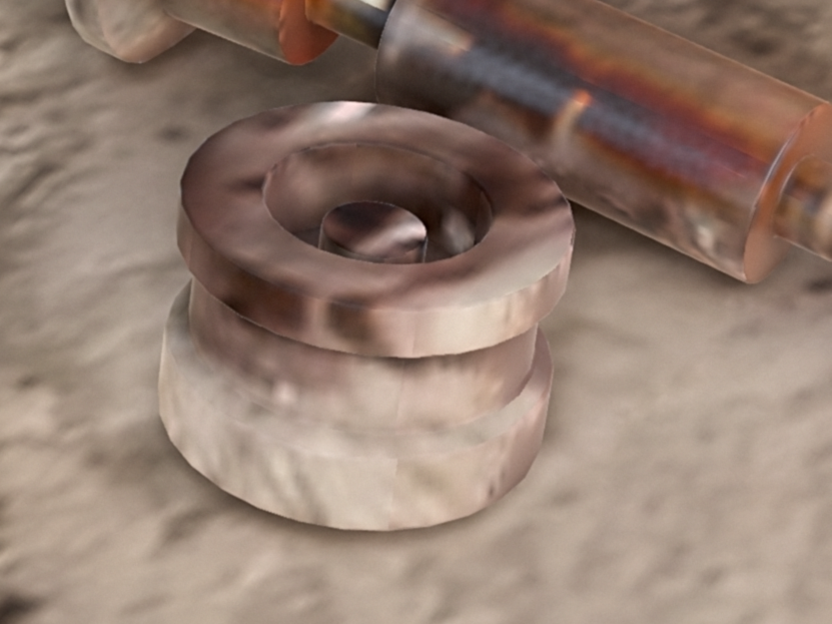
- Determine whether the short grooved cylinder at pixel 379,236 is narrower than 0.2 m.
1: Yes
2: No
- 1
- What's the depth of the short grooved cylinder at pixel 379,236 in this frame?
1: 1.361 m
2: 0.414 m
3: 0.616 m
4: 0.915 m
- 4
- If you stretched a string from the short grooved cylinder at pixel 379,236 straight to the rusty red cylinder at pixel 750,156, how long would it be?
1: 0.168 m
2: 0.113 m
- 2
